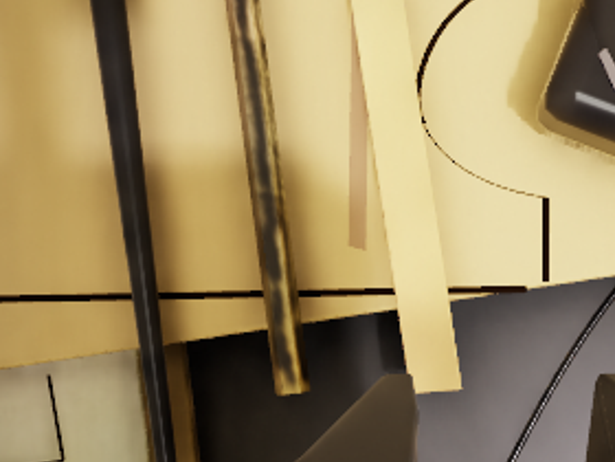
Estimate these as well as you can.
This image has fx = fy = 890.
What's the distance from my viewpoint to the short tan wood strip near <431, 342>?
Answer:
18.1 cm.
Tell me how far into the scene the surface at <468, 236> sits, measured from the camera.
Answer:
18.7 cm.
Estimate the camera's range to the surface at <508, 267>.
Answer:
18.5 cm.
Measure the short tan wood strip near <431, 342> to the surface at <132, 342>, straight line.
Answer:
6.3 cm.
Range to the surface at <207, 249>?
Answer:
19.1 cm.
